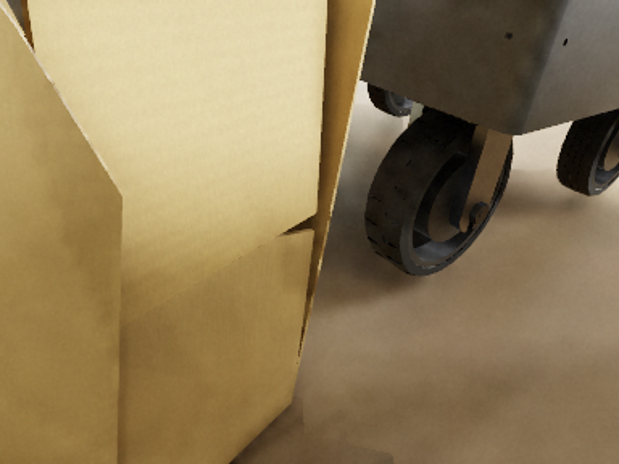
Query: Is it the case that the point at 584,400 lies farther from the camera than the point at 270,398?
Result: yes
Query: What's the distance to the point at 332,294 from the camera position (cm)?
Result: 48.7
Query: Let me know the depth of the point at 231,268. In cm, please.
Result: 23.6
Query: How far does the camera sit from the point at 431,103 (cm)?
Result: 35.1
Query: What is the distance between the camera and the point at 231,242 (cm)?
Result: 23.0
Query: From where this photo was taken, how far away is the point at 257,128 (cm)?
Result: 21.8
